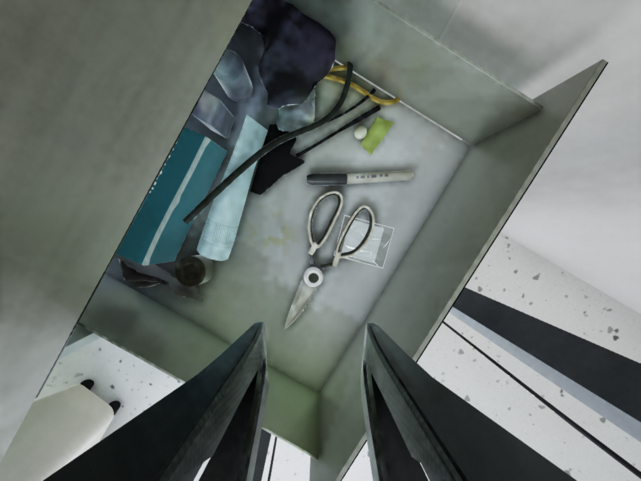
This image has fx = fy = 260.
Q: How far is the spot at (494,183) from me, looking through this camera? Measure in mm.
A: around 231 mm
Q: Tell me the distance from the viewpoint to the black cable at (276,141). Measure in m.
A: around 0.285 m
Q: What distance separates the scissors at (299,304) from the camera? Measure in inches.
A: around 12.8 in
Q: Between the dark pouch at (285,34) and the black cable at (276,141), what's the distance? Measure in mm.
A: around 109 mm
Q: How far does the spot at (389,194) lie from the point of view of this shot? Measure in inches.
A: around 13.1 in
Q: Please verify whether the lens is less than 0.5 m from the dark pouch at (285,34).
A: yes
